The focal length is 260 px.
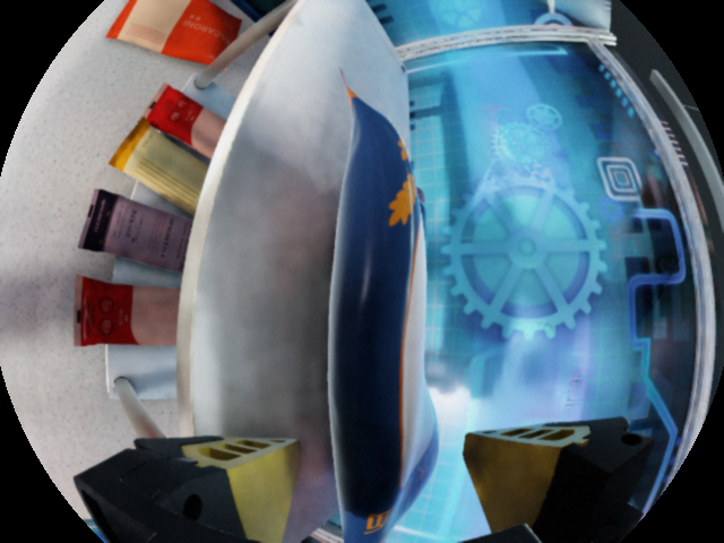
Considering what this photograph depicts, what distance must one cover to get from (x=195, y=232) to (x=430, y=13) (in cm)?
77.4

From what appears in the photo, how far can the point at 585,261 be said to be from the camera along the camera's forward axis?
0.966ft

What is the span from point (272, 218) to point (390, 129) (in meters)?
0.057

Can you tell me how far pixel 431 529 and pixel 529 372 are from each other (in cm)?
33.7

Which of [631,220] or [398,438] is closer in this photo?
[398,438]

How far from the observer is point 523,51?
0.400m

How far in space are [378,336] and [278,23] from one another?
361 millimetres

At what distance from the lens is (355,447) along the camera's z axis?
7.4 centimetres

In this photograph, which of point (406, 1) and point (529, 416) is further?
point (406, 1)

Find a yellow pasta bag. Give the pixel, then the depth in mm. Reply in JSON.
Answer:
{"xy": [140, 155], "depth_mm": 215}

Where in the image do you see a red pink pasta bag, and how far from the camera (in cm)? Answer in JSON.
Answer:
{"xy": [139, 313], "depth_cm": 22.1}

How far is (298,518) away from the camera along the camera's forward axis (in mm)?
92

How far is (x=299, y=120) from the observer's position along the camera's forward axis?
11.1 cm

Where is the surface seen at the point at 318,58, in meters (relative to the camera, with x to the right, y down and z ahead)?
(-0.027, -0.133, 0.121)

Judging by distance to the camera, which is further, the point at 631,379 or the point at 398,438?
the point at 631,379

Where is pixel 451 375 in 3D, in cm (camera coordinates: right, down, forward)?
(13.9, 16.0, 36.0)

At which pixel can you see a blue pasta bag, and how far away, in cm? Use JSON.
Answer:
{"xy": [384, 472], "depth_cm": 7.1}

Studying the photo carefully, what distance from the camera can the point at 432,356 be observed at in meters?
0.382

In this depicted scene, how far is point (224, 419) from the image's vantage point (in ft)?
0.236

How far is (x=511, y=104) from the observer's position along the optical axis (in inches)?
15.76
